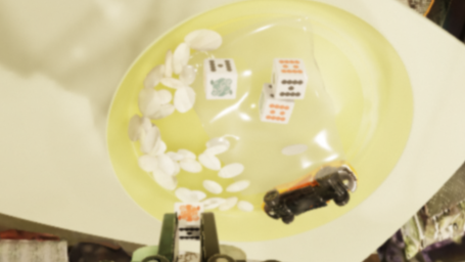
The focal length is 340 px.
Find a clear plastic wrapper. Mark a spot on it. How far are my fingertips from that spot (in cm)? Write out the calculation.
Where the fingertips would meet: pixel (189, 227), depth ≈ 17.7 cm
Clear plastic wrapper: pixel (265, 105), depth ≈ 17.2 cm
Forward = object depth − fingertip depth = 17.2 − 17.7 = -0.5 cm
Right of the fingertips ≈ 3.9 cm
Down from the fingertips ≈ -6.4 cm
Straight-line distance = √(forward² + right² + down²) = √((-0.5)² + 3.9² + (-6.4)²) = 7.5 cm
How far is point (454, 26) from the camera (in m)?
0.905
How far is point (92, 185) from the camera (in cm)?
24.4
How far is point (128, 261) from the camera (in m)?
1.733
